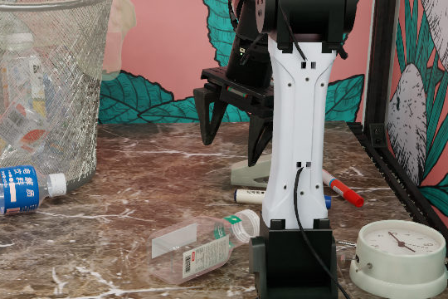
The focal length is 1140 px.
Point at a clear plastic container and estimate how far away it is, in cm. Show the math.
Pixel: (201, 238)
Edge pixels: (189, 218), (210, 270)
Size in pixels = √((210 - 189)² + (270 - 218)²) = 56 px
Actual size ≈ 7.1 cm
Distance from the camera = focal length · actual size / size in pixels = 1140 · 7.1 / 56 = 144.5 cm
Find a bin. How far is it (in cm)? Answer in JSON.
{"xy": [81, 178], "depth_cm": 165.3}
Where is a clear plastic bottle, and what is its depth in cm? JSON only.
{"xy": [2, 192], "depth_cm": 152.5}
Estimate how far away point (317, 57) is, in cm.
112.9
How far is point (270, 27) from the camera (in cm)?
112.3
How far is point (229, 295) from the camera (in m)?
1.358
